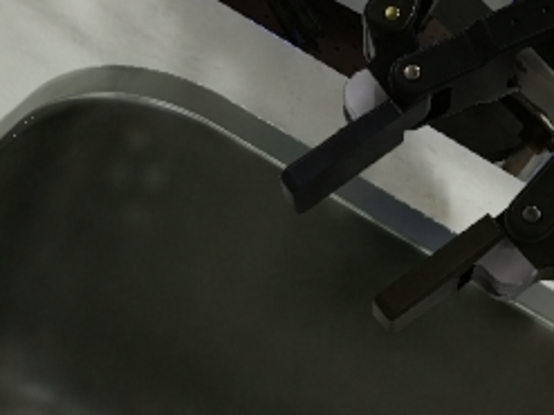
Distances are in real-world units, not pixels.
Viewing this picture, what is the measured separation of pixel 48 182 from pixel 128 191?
0.049m

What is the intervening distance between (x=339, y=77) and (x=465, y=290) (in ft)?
0.500

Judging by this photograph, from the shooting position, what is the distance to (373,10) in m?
0.282

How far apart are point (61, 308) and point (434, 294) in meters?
0.426

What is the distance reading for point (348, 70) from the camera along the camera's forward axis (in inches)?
36.26

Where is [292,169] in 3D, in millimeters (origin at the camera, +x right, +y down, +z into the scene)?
(4, -10, 273)

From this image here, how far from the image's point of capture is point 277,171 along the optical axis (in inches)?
22.81

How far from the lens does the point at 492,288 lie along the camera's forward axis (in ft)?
0.899

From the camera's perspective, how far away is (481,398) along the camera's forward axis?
2.063ft

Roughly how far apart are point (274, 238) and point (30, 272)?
14.8 cm

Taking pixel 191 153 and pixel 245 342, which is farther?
pixel 245 342

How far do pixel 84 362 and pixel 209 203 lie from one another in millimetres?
150

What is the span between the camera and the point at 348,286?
607 mm

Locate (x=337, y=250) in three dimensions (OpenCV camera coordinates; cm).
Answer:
(3.4, 2.4, 59.7)

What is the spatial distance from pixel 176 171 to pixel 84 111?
70 mm

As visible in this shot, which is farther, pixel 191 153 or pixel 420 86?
pixel 191 153

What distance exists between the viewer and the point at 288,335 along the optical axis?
634 millimetres

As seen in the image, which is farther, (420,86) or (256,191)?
(256,191)

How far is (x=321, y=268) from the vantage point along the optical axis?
0.605 metres

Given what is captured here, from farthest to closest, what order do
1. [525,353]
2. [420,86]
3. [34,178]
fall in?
1. [525,353]
2. [34,178]
3. [420,86]

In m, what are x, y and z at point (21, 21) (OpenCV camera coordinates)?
(-0.130, -0.094, 0.526)

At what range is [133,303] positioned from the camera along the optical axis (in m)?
0.646

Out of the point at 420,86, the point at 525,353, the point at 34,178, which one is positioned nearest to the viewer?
the point at 420,86
